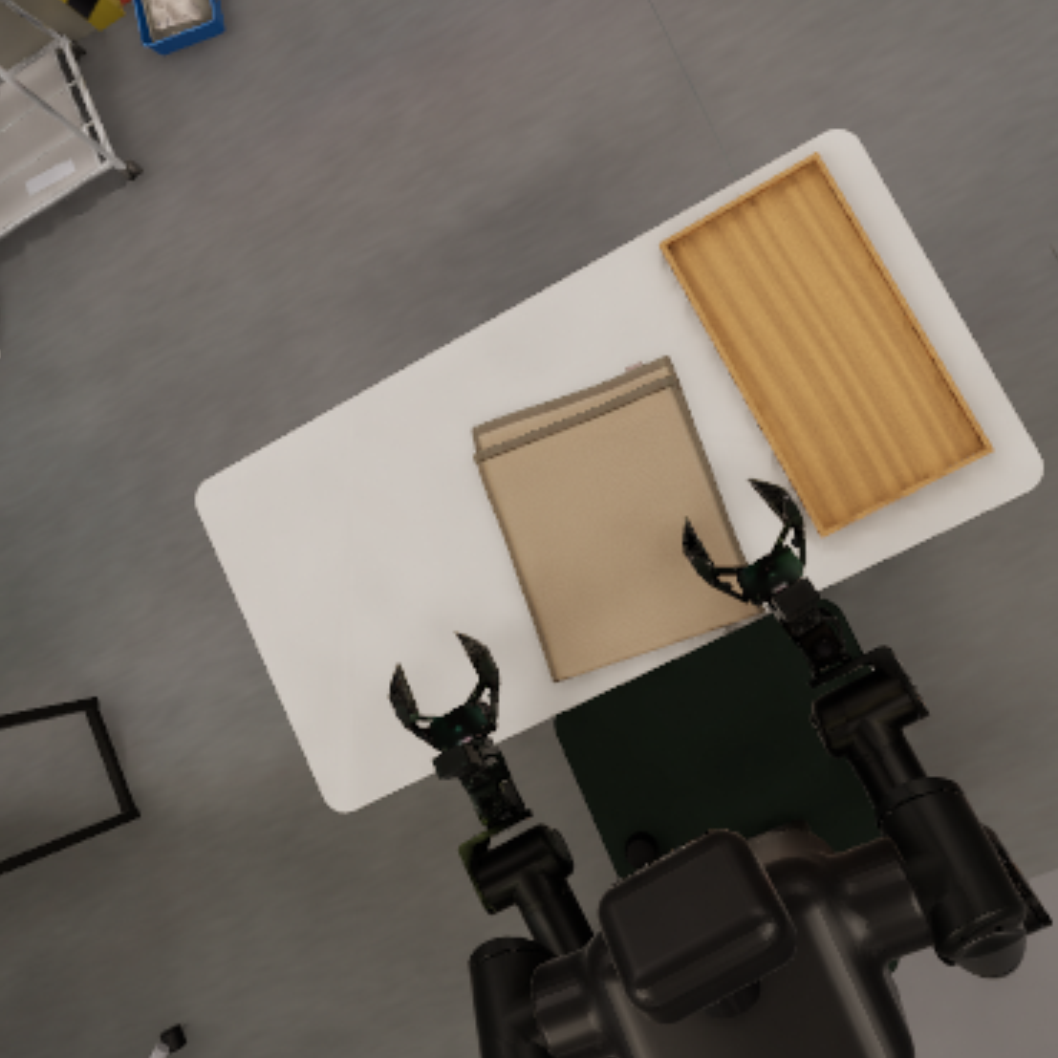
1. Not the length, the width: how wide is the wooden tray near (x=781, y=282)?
24 centimeters
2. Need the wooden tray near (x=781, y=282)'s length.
48 centimeters
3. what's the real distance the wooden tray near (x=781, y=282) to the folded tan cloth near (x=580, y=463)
40 centimeters
